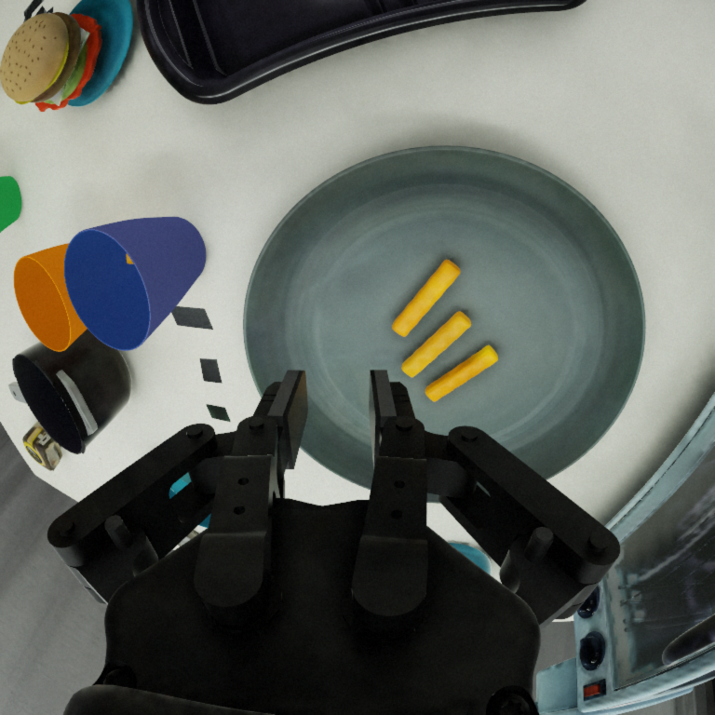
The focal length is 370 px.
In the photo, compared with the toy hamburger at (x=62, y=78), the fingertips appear lower.
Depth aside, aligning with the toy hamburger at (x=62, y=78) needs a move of 191 mm left and 190 mm up.
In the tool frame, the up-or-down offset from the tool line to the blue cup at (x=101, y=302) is 26 mm up.
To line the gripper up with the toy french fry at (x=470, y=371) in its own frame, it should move 81 mm right and 27 mm down.
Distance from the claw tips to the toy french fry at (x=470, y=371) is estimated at 117 mm.
